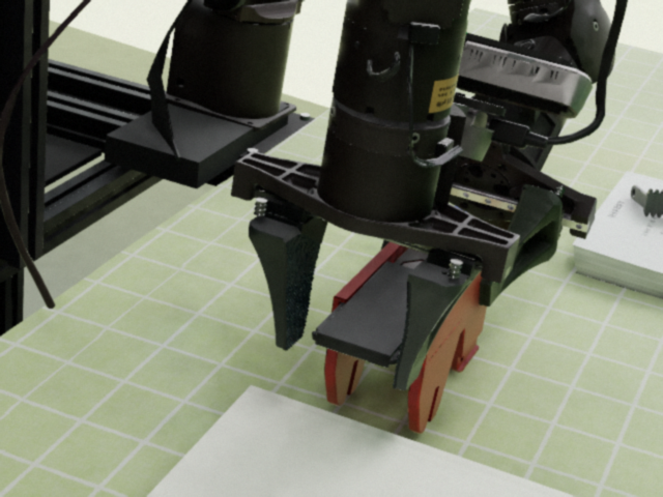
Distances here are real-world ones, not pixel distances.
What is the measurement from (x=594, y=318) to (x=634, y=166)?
0.998ft

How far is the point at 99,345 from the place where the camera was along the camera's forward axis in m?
0.844

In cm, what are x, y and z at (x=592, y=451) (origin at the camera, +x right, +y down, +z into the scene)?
(15.0, 11.8, 80.2)

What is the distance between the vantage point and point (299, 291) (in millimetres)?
714

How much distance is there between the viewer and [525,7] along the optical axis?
0.954m

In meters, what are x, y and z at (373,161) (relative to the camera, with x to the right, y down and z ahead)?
(0.019, -0.040, 0.641)

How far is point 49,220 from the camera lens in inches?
42.75

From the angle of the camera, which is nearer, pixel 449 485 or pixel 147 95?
pixel 449 485

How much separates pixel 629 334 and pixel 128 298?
1.098 ft

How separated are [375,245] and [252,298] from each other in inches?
5.15

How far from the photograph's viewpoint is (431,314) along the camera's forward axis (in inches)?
26.11

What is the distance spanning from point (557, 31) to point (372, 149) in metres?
0.350

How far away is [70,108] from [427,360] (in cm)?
56.9

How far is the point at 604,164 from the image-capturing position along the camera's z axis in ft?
3.979

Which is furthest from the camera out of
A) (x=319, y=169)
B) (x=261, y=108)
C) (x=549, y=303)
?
(x=261, y=108)

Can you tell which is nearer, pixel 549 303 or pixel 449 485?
pixel 449 485

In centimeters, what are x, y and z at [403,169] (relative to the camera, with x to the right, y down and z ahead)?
(3.3, -3.7, 64.3)

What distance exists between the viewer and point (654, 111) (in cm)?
135.5

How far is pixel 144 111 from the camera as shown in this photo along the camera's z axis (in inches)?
50.07

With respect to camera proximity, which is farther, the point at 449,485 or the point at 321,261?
the point at 321,261

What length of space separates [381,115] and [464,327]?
0.225 meters

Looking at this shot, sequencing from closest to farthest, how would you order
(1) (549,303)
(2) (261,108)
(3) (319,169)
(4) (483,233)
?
(4) (483,233)
(3) (319,169)
(1) (549,303)
(2) (261,108)

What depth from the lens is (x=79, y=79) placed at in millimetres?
1284
